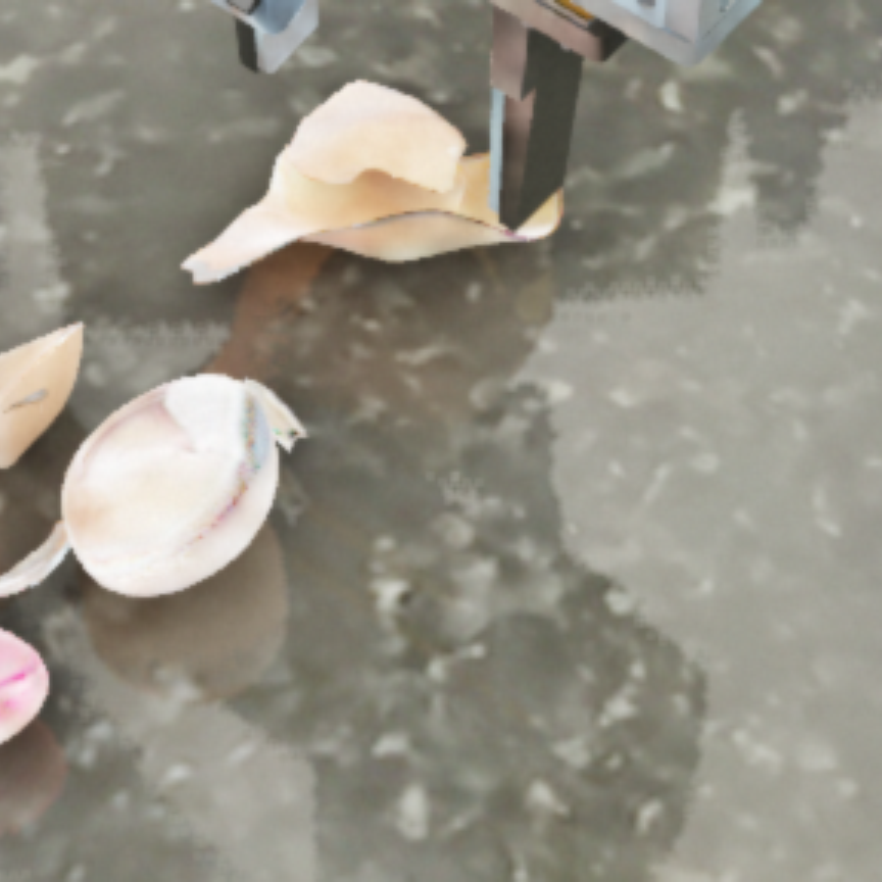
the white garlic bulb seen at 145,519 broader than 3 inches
No
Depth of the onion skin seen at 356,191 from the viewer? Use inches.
22.5 inches
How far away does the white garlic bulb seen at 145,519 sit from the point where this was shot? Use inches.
19.2 inches
